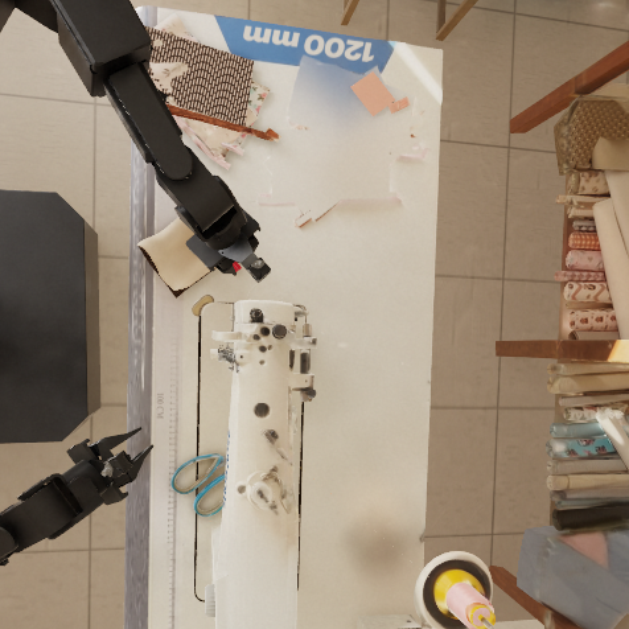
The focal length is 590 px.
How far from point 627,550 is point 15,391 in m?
1.663

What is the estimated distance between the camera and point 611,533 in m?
1.595

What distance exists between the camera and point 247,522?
0.796m

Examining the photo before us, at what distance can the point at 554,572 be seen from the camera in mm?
1535

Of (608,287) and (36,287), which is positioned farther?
(608,287)

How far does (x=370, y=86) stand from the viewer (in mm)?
1093

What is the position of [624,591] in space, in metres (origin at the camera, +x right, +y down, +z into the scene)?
(0.855, 0.764, 1.564)

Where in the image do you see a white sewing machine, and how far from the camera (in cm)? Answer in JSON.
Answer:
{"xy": [264, 615], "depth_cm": 79.3}

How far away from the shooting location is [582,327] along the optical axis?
5.399 feet

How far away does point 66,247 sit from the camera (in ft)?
4.818

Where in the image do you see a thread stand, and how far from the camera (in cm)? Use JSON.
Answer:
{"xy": [475, 570], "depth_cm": 88.7}

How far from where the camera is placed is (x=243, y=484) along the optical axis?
798mm

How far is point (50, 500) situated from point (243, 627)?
31.6 cm

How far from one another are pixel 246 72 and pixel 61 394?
2.894 feet

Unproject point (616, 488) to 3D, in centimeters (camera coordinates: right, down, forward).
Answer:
(86.0, 49.6, 164.4)

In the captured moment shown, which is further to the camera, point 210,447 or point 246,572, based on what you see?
point 210,447

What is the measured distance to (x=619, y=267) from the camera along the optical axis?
1.644 metres

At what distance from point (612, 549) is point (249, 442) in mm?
1292

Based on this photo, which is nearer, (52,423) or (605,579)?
(52,423)
